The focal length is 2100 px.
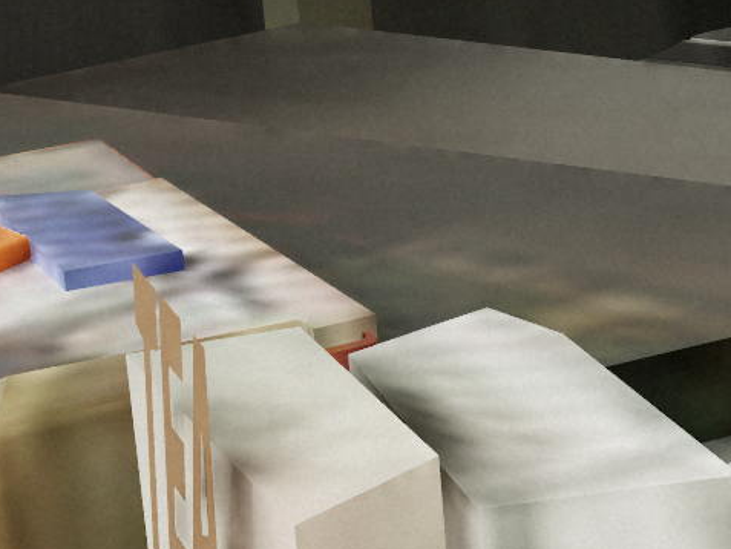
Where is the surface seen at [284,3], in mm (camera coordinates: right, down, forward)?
(-56, -188, 1457)

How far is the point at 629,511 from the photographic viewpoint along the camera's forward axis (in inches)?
12.87

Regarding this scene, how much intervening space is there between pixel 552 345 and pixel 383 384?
3.5 centimetres

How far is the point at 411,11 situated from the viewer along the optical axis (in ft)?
5.470

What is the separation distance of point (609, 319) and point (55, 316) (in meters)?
0.173

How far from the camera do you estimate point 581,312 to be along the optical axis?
64.9 cm

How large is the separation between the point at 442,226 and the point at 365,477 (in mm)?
454

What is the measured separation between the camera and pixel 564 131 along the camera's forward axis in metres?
1.040

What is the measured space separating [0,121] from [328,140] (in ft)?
0.641

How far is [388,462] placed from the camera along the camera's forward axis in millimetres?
317

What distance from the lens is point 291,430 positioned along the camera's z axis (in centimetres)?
33.4

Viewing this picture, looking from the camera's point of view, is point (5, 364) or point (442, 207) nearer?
point (5, 364)

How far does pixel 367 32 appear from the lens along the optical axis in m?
1.375

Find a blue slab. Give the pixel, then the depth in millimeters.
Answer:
[59,239], 625 millimeters

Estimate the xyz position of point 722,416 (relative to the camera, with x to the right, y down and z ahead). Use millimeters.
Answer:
(104, 41, 619)

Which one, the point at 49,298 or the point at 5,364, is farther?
the point at 49,298

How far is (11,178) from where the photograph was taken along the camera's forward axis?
75.0 cm
